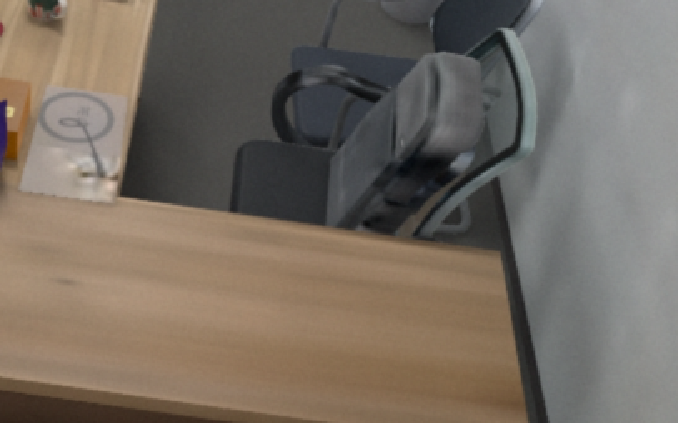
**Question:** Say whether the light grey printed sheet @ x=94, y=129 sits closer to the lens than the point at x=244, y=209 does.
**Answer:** yes

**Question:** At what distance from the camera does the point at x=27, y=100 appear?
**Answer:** 2.29 m

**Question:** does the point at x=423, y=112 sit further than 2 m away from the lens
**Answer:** yes

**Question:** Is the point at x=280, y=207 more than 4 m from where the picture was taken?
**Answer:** no

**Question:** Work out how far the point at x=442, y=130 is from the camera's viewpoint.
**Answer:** 2.48 m

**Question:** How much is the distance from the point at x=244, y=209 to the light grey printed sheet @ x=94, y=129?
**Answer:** 0.52 m

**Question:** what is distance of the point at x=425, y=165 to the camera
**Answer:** 2.53 m

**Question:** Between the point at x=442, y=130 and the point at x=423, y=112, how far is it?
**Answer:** 0.07 m

